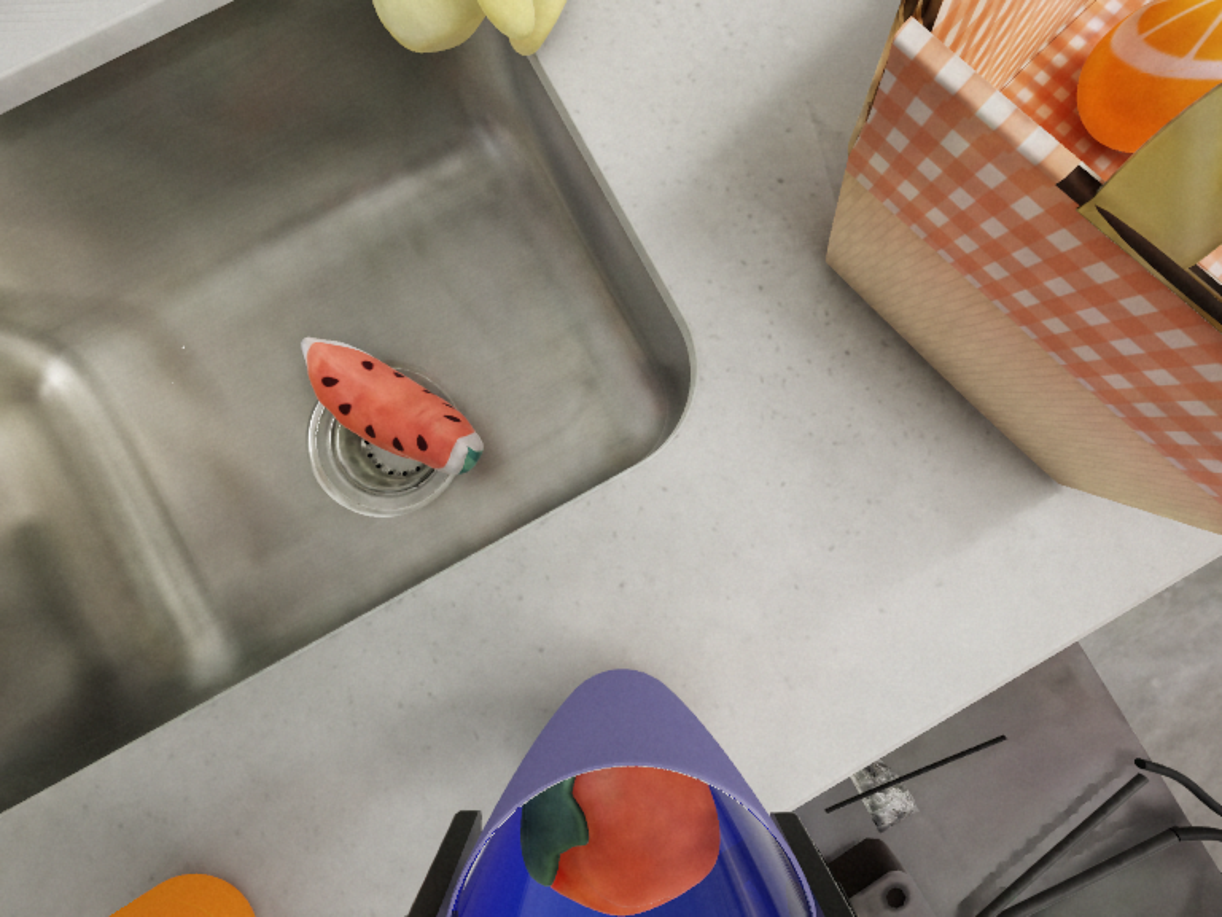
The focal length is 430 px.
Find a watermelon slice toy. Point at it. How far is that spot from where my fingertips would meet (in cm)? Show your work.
Where the fingertips would meet: pixel (626, 822), depth ~ 12.1 cm
Watermelon slice toy: pixel (338, 365), depth ~ 27.9 cm
Forward = object depth - fingertip depth = 27.9 - 12.1 = 15.8 cm
Right of the fingertips ~ -18.0 cm
Down from the fingertips ~ -16.2 cm
Straight-line distance = sqrt(forward**2 + right**2 + down**2) = sqrt(15.8**2 + (-18.0)**2 + (-16.2)**2) = 28.9 cm
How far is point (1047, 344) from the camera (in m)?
0.12
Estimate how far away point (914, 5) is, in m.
0.09
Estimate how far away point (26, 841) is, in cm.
16.6
